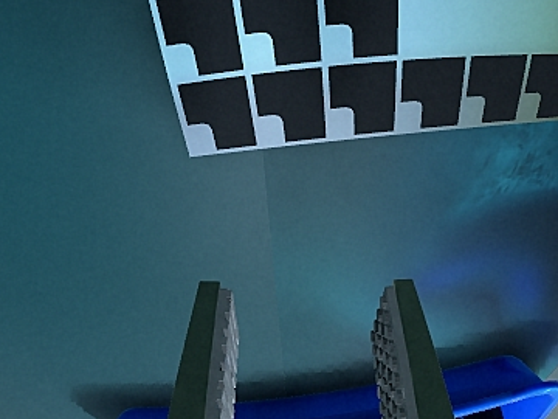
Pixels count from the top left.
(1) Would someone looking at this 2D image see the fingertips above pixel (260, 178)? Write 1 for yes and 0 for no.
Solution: 0.
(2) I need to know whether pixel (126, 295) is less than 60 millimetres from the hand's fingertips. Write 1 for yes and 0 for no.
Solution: 0
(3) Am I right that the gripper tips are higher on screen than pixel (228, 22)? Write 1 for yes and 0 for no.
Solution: 0.
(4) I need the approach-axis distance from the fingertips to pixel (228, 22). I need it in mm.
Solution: It's 66 millimetres.
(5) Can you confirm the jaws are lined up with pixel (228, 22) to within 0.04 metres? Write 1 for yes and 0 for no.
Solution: 0
